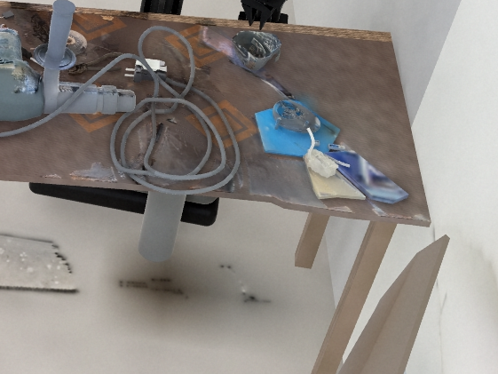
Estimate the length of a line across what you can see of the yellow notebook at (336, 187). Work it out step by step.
Physical size ≈ 12.3 cm
Endpoints: (308, 175), (362, 199)
Size in the image = √((362 - 308)² + (199 - 175)²) = 59 px
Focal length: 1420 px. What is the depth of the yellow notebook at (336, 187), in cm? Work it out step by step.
Depth = focal length · physical size / size in the image = 1420 · 12.3 / 59 = 296.0 cm
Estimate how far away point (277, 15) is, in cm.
344.3
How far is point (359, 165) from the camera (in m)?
2.984
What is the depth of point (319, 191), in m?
2.918
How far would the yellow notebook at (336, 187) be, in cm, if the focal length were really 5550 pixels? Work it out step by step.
Depth = focal length · physical size / size in the image = 5550 · 12.3 / 59 = 1157.0 cm
